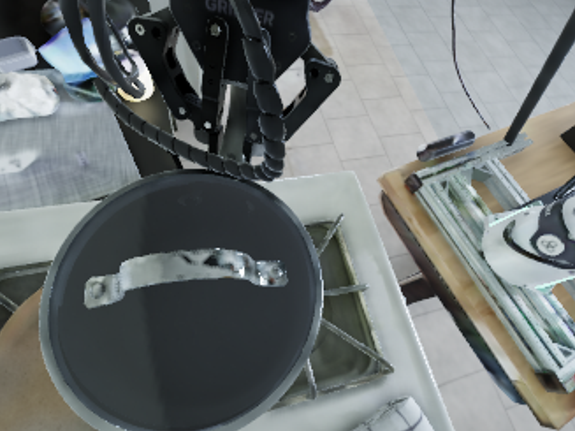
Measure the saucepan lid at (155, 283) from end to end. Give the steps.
True size ≈ 16.5 cm
Edge pixels: (86, 213), (274, 402)
Size in pixels = √((274 − 86)² + (402 − 213)²) = 267 px
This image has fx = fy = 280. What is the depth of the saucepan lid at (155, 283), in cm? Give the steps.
Depth = focal length × true size / size in pixels = 280 × 16.5 / 267 = 17.3 cm
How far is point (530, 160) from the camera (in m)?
0.768
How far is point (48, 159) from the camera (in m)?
0.550
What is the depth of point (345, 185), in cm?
42.5
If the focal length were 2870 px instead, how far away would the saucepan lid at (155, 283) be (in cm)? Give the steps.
Depth = focal length × true size / size in pixels = 2870 × 16.5 / 267 = 177.4 cm
